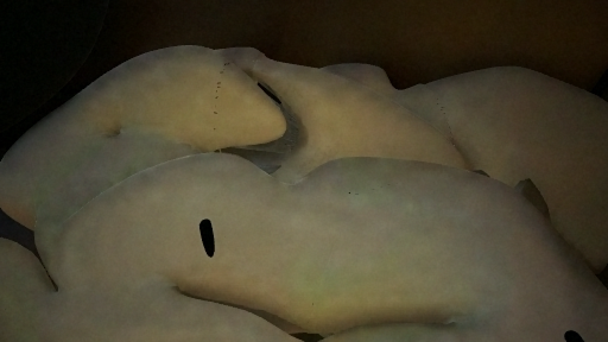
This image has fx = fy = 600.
the crumpled cloth at (127,130) distance to camera	256 mm
the point at (587,192) distance from lens	260 mm
est. distance the crumpled cloth at (127,130) to the point at (555,204)	184 mm
the point at (255,24) distance to camera	324 mm
range to the point at (162,200)	190 mm
